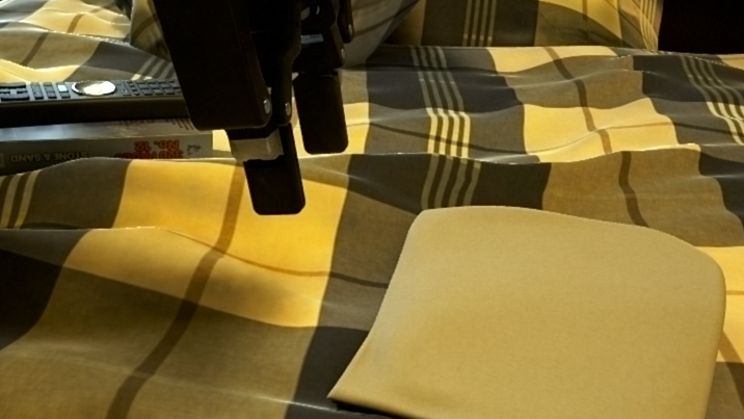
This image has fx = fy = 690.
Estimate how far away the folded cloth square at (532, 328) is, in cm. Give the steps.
True size ≈ 17.0 cm
Opposite edges: (387, 289), (712, 377)
Size in pixels = √((712 - 387)² + (377 - 289)²) = 337 px
Distance from the camera = focal length · true size / size in pixels = 690 · 17.0 / 337 = 34.8 cm
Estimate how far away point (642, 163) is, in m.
0.595
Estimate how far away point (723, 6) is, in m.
1.317
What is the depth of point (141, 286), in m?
0.411
